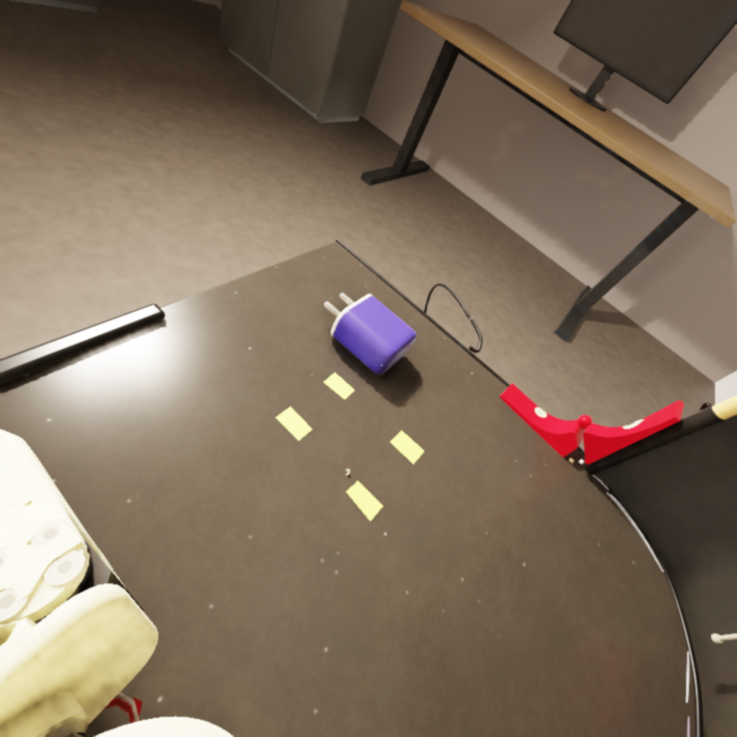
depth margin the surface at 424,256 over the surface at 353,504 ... 1644 mm
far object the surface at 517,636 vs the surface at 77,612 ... the surface at 517,636
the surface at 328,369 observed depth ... 271 mm
